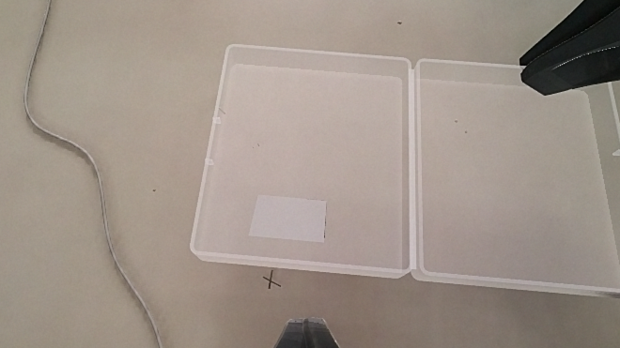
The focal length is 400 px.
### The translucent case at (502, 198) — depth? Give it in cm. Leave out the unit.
18.9

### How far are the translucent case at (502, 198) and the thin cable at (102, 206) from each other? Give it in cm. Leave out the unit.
20.6

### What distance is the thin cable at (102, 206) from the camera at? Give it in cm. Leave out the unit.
21.6

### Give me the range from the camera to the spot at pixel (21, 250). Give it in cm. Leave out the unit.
20.7

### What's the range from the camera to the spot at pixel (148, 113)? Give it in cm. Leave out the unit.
24.4

